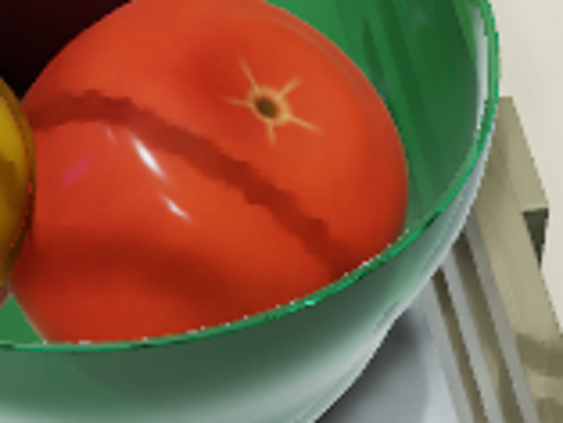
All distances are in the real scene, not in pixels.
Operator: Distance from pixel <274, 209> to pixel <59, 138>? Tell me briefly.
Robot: approx 1.6in
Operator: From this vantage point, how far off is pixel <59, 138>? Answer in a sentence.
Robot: It's 22.0in away.
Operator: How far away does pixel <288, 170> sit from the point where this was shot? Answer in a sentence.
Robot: I'd estimate 21.9in.
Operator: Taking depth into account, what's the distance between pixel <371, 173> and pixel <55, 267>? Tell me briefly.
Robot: Around 2.3in.
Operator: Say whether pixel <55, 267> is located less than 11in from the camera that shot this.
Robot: No
